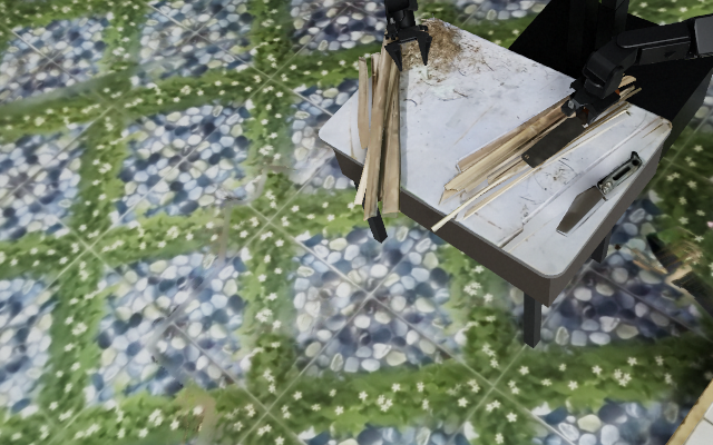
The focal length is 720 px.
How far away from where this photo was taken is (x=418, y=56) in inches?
81.30

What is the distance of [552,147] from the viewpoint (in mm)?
1730

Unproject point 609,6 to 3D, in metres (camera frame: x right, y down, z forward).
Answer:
(0.721, -0.617, 2.052)

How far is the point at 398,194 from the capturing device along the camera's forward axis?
1824 mm

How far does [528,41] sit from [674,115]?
21.99 inches

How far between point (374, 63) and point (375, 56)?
3.2cm

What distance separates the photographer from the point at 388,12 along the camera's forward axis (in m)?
1.882

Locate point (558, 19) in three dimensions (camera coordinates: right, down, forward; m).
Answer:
(0.712, -0.715, 2.537)

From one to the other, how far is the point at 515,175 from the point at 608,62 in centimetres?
36.1

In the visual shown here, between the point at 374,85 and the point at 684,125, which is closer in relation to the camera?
the point at 374,85

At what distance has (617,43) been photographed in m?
1.580

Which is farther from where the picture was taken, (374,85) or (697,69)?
(697,69)

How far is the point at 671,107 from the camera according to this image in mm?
2261

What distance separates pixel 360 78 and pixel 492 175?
0.509 m

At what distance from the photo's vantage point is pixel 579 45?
7.390 ft

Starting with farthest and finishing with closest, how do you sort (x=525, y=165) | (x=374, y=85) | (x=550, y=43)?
(x=550, y=43) → (x=374, y=85) → (x=525, y=165)

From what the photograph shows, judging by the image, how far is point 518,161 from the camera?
5.959 ft
